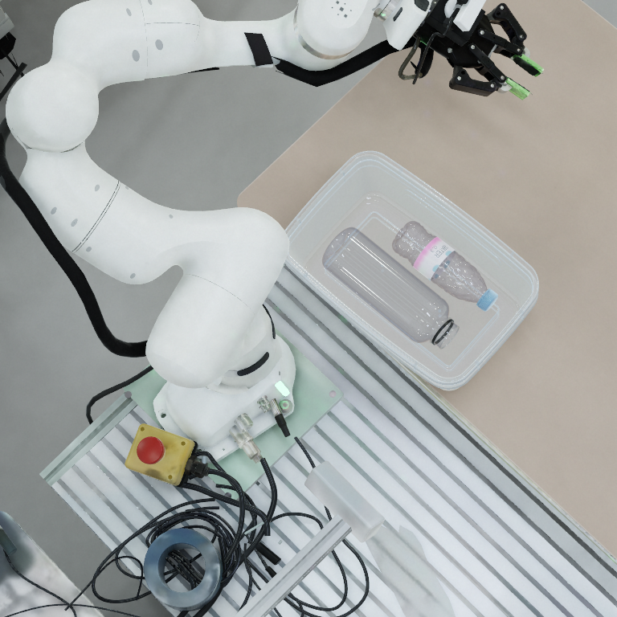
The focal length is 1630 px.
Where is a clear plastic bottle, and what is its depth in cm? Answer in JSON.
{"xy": [350, 254], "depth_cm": 229.3}
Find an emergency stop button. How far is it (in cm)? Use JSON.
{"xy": [169, 461], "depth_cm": 239.4}
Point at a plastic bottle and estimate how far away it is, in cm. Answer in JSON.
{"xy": [439, 260], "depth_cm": 229.5}
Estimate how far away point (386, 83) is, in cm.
248.2
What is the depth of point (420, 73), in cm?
222.5
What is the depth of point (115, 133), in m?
3.457
